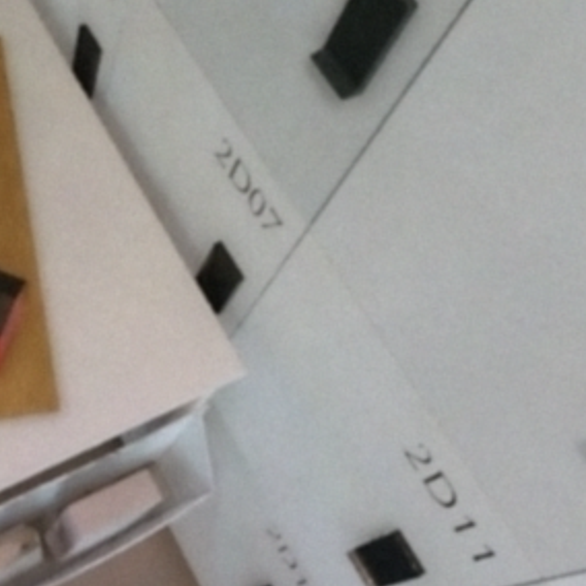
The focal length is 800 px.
Question: how far away is the pale box seen at (71, 535) from the camera in this shot
Reply in plain English.
Answer: Its depth is about 957 millimetres.

Question: Range to the point at (386, 95)? Reply in plain English.
Answer: 669 millimetres or so.

Question: Compute the depth of the point at (483, 213) in camera coordinates. Reply in plain English.
Answer: 635 millimetres from the camera.

Question: Is the point at (582, 114) less than 1000 millimetres out from the lens?
Answer: yes

